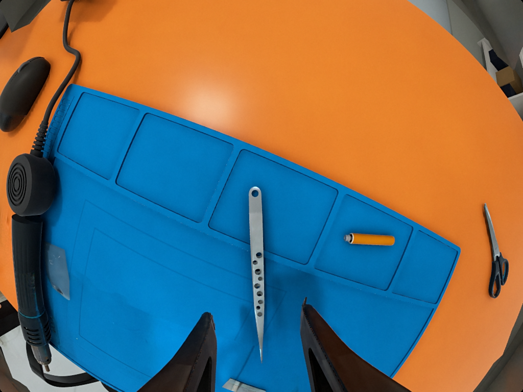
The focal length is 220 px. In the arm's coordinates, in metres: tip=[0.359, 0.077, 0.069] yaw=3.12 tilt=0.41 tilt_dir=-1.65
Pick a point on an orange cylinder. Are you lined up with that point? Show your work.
Orange cylinder: at (386, 241)
Where the gripper would land: (253, 276)
Error right in the image ≈ 0.106 m
Error up in the image ≈ 0.014 m
Image right, in the arm's axes = (cos(yaw), sin(yaw)) = (cos(3.12), sin(3.12)) = (-1.000, 0.022)
Image up, in the arm's axes = (-sin(yaw), cos(yaw)) = (-0.022, -1.000)
Move = error right × image right + error up × image up = 0.106 × (-1.000, 0.022) + 0.014 × (-0.022, -1.000) = (-0.106, -0.012) m
New position = tip + move = (0.359, 0.077) + (-0.106, -0.012) = (0.253, 0.065) m
Length of the move = √((-0.106)² + (-0.012)²) = 0.107 m
Lined up (within 0.02 m)? 0.107 ≥ 0.02, so no
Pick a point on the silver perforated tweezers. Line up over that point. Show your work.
Silver perforated tweezers: at (258, 218)
Where the gripper would land: (253, 276)
Error right in the image ≈ 0.005 m
Error up in the image ≈ 0.039 m
Image right, in the arm's axes = (cos(yaw), sin(yaw)) = (cos(3.12), sin(3.12)) = (-1.000, 0.022)
Image up, in the arm's axes = (-sin(yaw), cos(yaw)) = (-0.022, -1.000)
Move = error right × image right + error up × image up = 0.005 × (-1.000, 0.022) + 0.039 × (-0.022, -1.000) = (-0.006, -0.039) m
New position = tip + move = (0.359, 0.077) + (-0.006, -0.039) = (0.353, 0.038) m
Length of the move = √((-0.006)² + (-0.039)²) = 0.039 m
Lined up before moving (within 0.02 m)? 0.039 ≥ 0.02, so no
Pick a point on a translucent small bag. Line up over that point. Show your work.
Translucent small bag: at (51, 261)
Where the gripper would land: (253, 276)
Error right in the image ≈ -0.199 m
Error up in the image ≈ 0.000 m
Image right, in the arm's axes = (cos(yaw), sin(yaw)) = (cos(3.12), sin(3.12)) = (-1.000, 0.022)
Image up, in the arm's axes = (-sin(yaw), cos(yaw)) = (-0.022, -1.000)
Move = error right × image right + error up × image up = -0.199 × (-1.000, 0.022) + 0.000 × (-0.022, -1.000) = (0.199, -0.004) m
New position = tip + move = (0.359, 0.077) + (0.199, -0.004) = (0.558, 0.073) m
Length of the move = √(0.199² + (-0.004)²) = 0.199 m
Lined up before moving (within 0.02 m)? 0.199 ≥ 0.02, so no
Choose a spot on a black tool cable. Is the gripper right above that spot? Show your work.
Black tool cable: at (67, 80)
Where the gripper would land: (253, 276)
Error right in the image ≈ -0.178 m
Error up in the image ≈ 0.175 m
Image right, in the arm's axes = (cos(yaw), sin(yaw)) = (cos(3.12), sin(3.12)) = (-1.000, 0.022)
Image up, in the arm's axes = (-sin(yaw), cos(yaw)) = (-0.022, -1.000)
Move = error right × image right + error up × image up = -0.178 × (-1.000, 0.022) + 0.175 × (-0.022, -1.000) = (0.174, -0.179) m
New position = tip + move = (0.359, 0.077) + (0.174, -0.179) = (0.533, -0.102) m
Length of the move = √(0.174² + (-0.179)²) = 0.250 m
Lined up (within 0.02 m)? 0.250 ≥ 0.02, so no
